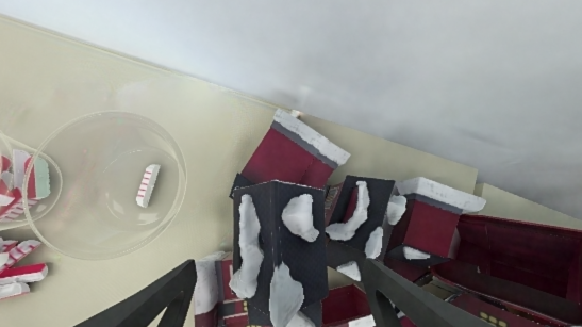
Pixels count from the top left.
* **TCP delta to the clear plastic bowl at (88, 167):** 21.9 cm left, then 1.2 cm up, then 14.3 cm forward
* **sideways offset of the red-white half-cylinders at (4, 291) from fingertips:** 29.1 cm left
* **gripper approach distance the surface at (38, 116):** 19.1 cm
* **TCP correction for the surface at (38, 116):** 30.4 cm left, then 6.5 cm up
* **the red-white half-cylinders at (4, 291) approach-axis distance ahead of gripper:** 7.8 cm
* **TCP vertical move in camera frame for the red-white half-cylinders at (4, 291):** Down
